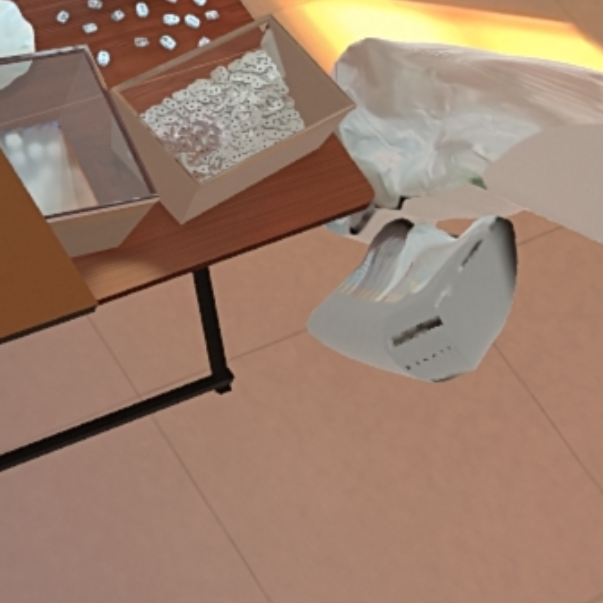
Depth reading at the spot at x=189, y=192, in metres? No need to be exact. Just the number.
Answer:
2.7
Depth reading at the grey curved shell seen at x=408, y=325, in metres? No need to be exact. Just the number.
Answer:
3.0
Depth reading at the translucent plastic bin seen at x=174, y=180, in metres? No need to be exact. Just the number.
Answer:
2.8
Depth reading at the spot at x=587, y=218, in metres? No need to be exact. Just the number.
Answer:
3.1
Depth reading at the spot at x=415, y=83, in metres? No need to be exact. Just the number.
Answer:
3.3
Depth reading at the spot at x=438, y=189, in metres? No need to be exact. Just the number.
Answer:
3.2
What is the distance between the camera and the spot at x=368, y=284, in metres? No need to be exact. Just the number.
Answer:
3.3
